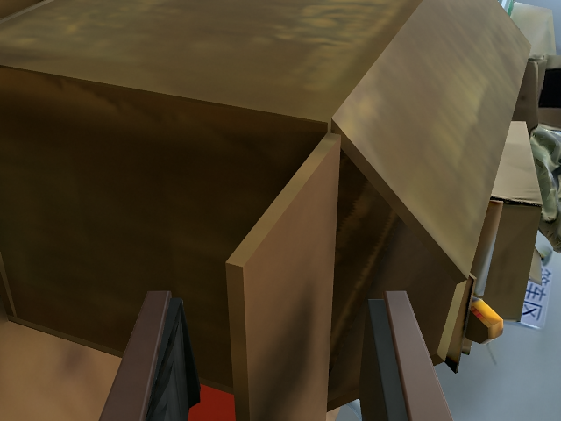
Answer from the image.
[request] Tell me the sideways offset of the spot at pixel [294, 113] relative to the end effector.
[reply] right by 0.3 centimeters
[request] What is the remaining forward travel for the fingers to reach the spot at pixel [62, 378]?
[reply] about 6.7 centimeters
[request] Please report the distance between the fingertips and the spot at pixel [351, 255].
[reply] about 9.3 centimeters
